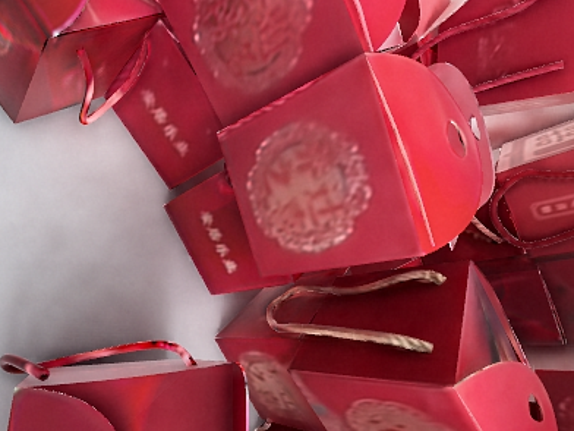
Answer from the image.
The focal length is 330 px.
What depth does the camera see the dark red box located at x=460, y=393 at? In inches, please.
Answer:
The depth is 5.8 inches.
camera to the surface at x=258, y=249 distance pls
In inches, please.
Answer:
The camera is 7.7 inches from the surface at x=258, y=249.
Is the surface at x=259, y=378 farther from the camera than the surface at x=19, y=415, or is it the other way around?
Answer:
The surface at x=259, y=378 is the farther one.
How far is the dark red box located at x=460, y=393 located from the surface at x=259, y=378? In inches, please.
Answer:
They're about 6.2 inches apart.
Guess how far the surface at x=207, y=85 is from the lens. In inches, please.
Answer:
The depth is 7.9 inches.
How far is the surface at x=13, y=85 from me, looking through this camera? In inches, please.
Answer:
Estimated at 6.7 inches.
